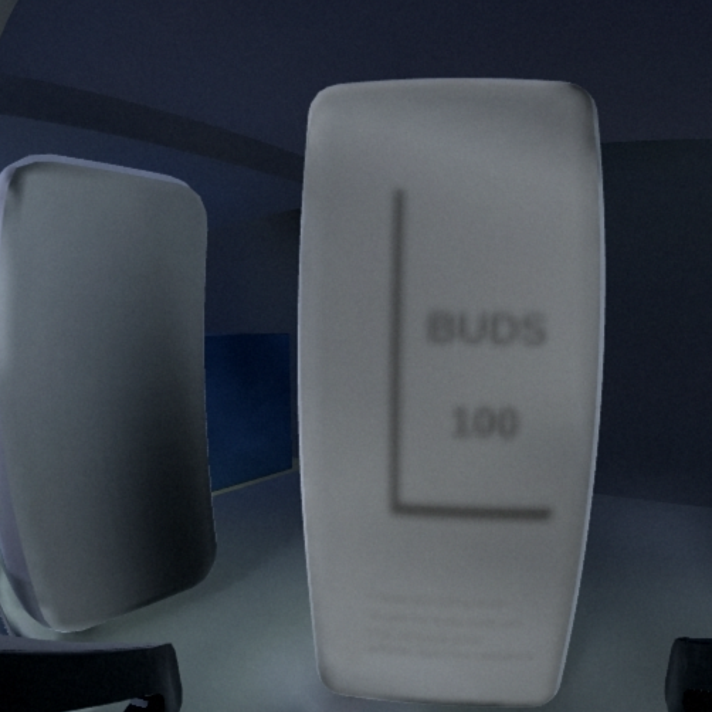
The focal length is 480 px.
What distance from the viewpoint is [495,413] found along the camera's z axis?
3.85 inches

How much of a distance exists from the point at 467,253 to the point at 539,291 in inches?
0.68

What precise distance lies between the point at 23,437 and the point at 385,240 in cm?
11.4

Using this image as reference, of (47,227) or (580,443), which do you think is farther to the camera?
(47,227)

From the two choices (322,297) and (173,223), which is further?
(173,223)

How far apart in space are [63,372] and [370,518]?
97 mm

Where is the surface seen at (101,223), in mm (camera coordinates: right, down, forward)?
(-79, -40, 129)

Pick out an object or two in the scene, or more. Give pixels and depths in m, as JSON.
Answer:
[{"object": "white box", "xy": [417, 274], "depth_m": 0.100}, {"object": "white container", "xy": [126, 352], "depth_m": 0.140}]

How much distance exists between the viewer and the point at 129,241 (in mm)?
138

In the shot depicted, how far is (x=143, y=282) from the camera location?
5.64 inches

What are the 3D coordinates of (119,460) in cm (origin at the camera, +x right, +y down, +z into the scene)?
(-7.6, 3.2, 13.8)

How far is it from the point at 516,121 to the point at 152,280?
117 mm

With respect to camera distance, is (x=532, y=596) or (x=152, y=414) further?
(x=152, y=414)

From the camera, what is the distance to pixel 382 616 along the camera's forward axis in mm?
106

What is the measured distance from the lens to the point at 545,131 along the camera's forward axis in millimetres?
91

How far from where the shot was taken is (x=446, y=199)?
98mm

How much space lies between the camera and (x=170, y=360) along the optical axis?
15.3 centimetres

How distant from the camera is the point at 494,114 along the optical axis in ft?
0.31
